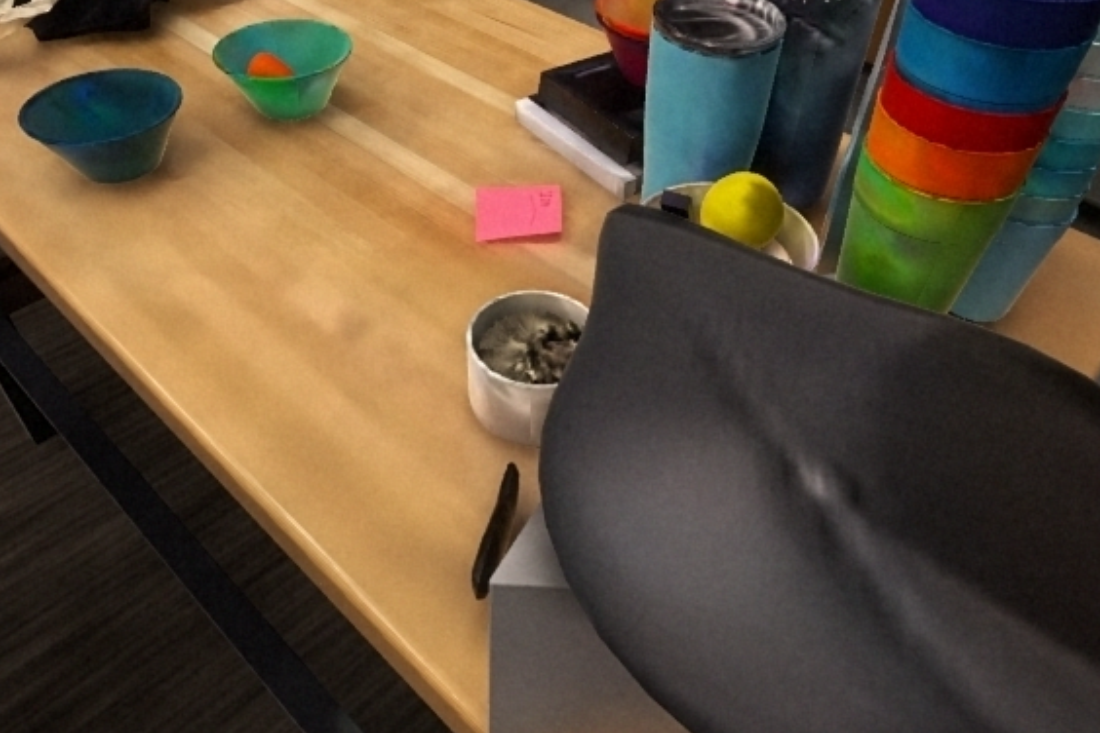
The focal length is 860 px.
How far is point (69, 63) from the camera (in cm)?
84.8
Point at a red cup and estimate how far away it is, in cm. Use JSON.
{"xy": [1026, 133], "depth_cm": 42.7}
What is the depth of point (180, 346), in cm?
56.5
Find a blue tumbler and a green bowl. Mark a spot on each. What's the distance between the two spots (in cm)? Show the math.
Blue tumbler: at (703, 30), depth ≈ 55.0 cm
Green bowl: at (320, 51), depth ≈ 80.8 cm
Difference across the image ≈ 32.0 cm
Depth difference = 80.8 − 55.0 = 25.8 cm
Total distance = √(difference across the image² + depth difference²) = √(32.0² + 25.8²) = 41.1 cm
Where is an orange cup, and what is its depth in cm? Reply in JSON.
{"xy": [909, 164], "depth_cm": 45.4}
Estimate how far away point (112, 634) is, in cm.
145.5
